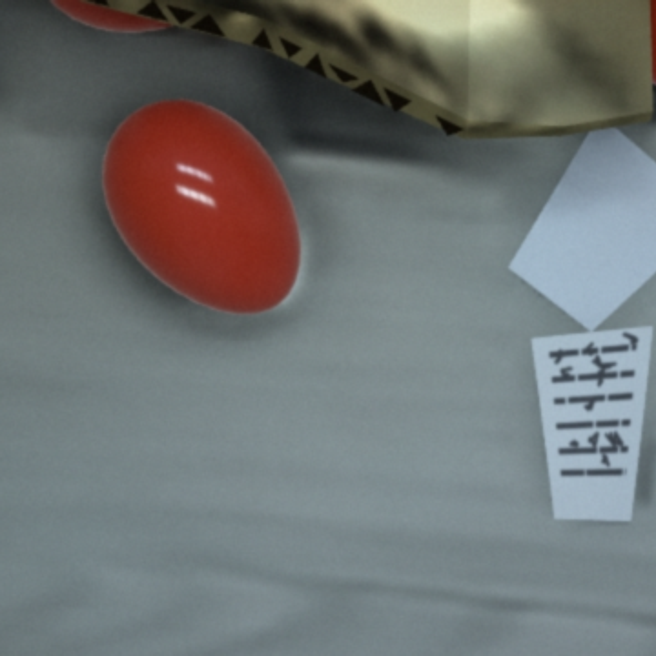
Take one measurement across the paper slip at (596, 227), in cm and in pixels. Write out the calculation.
Real size ≈ 2.3 cm
Endpoints: (554, 190), (652, 276)
Size in pixels = sqrt((652 - 554)^2 + (276 - 190)^2) = 130 px
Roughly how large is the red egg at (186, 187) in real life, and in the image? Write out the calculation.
Real size ≈ 4.0 cm
Endpoints: (122, 123), (289, 291)
Size in pixels = sqrt((289 - 122)^2 + (291 - 123)^2) = 237 px
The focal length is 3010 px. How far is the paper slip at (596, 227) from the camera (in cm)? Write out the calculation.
Distance = focal length * real size / size in pixels = 3010 * 2.3 / 130 = 53.3 cm
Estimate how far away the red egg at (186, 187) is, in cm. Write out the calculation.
Distance = focal length * real size / size in pixels = 3010 * 4.0 / 237 = 50.8 cm
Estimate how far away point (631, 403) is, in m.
0.52
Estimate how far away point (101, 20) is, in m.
0.50
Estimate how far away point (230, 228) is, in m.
0.49
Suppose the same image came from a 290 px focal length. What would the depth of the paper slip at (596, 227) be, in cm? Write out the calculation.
Distance = focal length * real size / size in pixels = 290 * 2.3 / 130 = 5.1 cm
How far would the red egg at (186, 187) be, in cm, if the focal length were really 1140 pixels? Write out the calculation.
Distance = focal length * real size / size in pixels = 1140 * 4.0 / 237 = 19.2 cm
